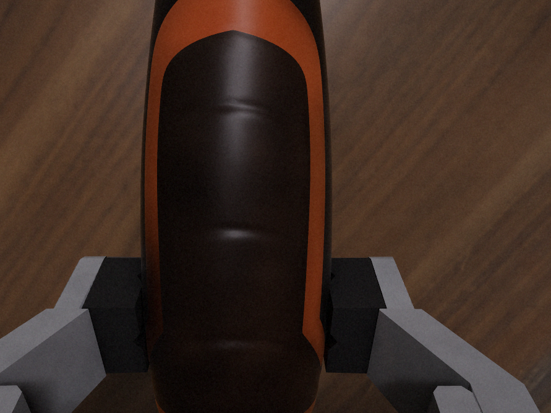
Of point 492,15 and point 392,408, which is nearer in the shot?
point 492,15

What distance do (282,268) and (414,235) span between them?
0.148 meters

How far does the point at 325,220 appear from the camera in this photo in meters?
0.082

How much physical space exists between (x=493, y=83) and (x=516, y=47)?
0.65 inches

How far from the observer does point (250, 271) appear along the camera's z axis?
0.073 m

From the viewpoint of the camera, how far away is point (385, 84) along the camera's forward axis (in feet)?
0.644

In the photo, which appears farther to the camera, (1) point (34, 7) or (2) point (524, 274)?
(2) point (524, 274)

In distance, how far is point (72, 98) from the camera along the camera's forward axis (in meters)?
0.192

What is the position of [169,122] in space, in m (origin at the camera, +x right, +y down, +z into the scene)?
(-0.017, -0.013, 0.073)

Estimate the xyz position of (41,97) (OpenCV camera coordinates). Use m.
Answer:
(-0.098, -0.046, 0.191)

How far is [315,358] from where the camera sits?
0.278 feet

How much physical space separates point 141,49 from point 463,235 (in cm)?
16.1

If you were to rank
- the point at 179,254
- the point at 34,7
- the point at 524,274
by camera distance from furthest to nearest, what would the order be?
the point at 524,274 → the point at 34,7 → the point at 179,254

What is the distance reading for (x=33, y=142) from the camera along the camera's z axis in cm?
19.5

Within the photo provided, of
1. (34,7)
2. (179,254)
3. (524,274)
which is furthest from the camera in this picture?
(524,274)

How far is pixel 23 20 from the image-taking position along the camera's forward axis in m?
0.185

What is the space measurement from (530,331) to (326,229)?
18.6 centimetres

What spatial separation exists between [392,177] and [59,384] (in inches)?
6.29

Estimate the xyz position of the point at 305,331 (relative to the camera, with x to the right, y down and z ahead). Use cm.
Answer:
(0.5, 2.2, 8.0)

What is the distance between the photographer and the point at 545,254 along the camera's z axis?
0.703ft

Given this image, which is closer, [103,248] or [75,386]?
[75,386]

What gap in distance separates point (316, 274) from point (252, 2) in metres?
0.045

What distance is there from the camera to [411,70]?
0.196 metres
